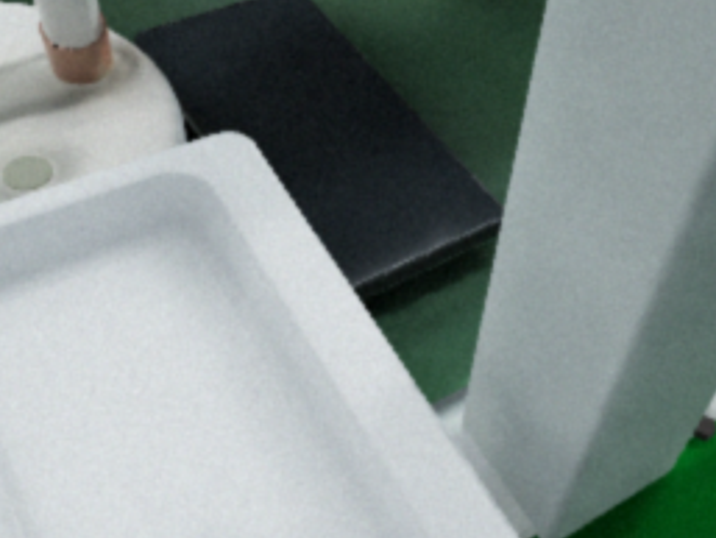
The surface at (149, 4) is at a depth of 45.9 cm.
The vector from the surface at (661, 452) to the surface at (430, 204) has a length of 12.7 cm.
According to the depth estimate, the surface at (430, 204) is 36.7 cm from the camera.
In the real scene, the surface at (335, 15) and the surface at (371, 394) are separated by 25.0 cm, point to point.
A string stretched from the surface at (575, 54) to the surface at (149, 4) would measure 31.0 cm.
